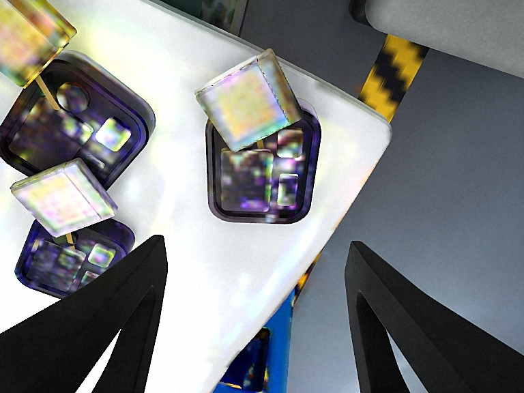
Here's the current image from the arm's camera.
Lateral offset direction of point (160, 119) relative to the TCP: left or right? left
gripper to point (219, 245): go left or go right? left
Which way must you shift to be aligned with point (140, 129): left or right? left
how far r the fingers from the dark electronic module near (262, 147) around 4.1 centimetres
